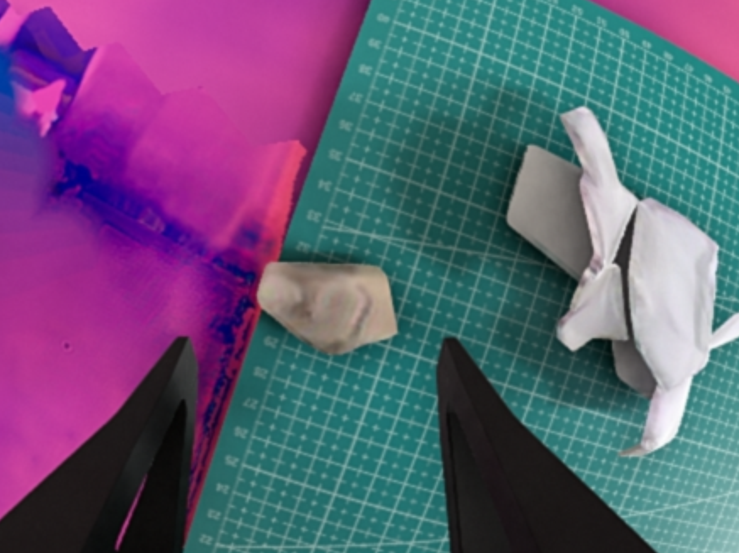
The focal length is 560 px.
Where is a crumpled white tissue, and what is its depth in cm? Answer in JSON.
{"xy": [601, 229], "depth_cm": 13.3}
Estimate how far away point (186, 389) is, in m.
0.127
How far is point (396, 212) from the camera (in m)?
0.168
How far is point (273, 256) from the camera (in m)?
0.173
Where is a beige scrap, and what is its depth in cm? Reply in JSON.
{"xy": [322, 293], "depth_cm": 15.8}
